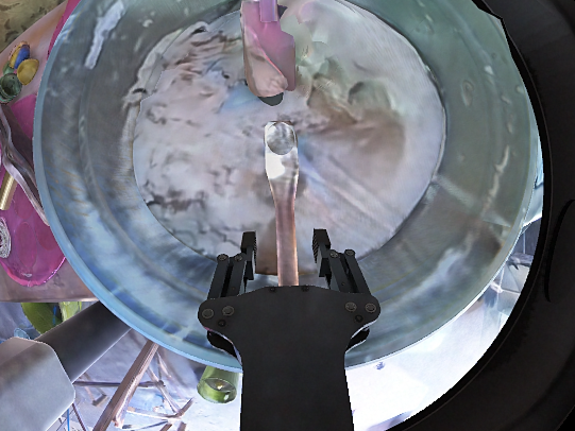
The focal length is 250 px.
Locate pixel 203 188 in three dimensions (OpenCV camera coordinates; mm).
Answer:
(-80, -26, 231)

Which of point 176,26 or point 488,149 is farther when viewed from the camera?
point 176,26

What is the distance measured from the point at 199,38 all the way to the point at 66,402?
671 millimetres

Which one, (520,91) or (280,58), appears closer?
(520,91)

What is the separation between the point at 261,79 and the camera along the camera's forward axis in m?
0.25

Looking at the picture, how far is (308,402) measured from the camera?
3.07 inches

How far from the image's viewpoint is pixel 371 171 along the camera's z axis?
0.795 feet

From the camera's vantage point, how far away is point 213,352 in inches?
5.14

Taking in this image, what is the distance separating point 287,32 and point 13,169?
44.7 centimetres

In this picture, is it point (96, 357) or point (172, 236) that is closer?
point (172, 236)

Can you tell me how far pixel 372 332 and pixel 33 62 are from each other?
2.253ft

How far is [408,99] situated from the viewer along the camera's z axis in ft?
0.75

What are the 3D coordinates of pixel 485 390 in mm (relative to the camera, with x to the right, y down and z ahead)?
(13, 12, 10)

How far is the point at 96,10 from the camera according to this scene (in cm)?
12.6

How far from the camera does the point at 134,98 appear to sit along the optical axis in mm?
222

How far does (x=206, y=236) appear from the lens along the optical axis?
0.23 meters

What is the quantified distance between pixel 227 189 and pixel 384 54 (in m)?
0.21
